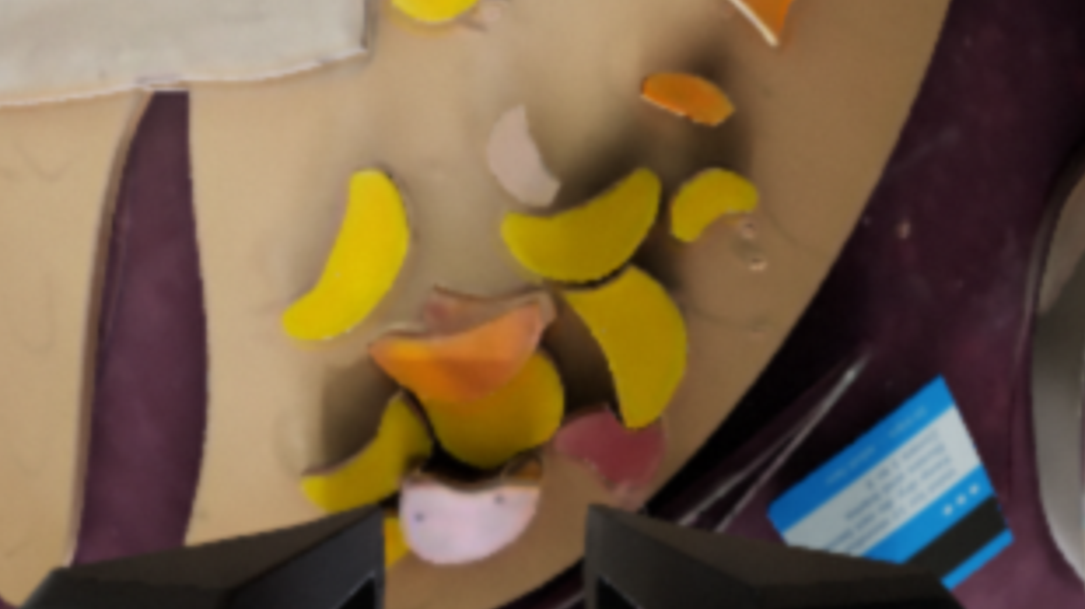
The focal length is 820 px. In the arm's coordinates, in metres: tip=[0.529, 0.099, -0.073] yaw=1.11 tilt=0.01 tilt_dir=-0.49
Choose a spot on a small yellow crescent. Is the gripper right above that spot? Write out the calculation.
Small yellow crescent: at (726, 194)
Spot straight below the gripper: (484, 500)
Error right in the image ≈ 0.042 m
Error up in the image ≈ 0.057 m
Image right, in the arm's axes = (cos(yaw), sin(yaw)) = (cos(1.11), sin(1.11)) = (0.445, 0.896)
Image up, in the arm's axes = (-sin(yaw), cos(yaw)) = (-0.896, 0.445)
Move = error right × image right + error up × image up = 0.042 × (0.445, 0.896) + 0.057 × (-0.896, 0.445) = (-0.032, 0.063) m
New position = tip + move = (0.529, 0.099) + (-0.032, 0.063) = (0.497, 0.162) m
Length of the move = √((-0.032)² + 0.063²) = 0.071 m
Lined up (within 0.02 m)? 0.071 ≥ 0.02, so no
